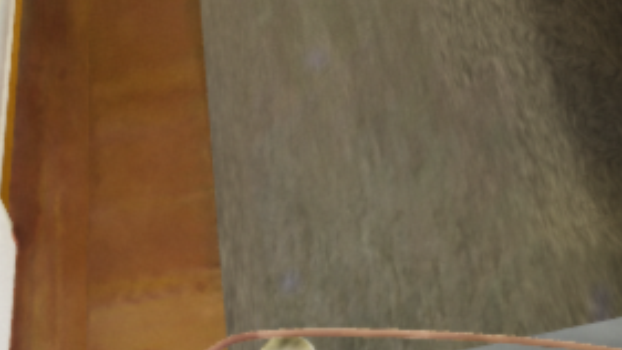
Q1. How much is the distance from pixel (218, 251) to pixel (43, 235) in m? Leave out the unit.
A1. 0.34

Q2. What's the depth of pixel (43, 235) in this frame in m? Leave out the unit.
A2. 2.07

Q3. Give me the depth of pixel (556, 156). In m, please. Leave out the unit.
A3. 2.07

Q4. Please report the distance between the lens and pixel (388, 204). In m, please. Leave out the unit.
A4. 2.04

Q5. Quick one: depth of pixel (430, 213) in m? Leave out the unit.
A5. 2.02

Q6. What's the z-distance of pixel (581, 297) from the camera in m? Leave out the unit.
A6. 1.87

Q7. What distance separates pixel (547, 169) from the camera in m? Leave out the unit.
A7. 2.06

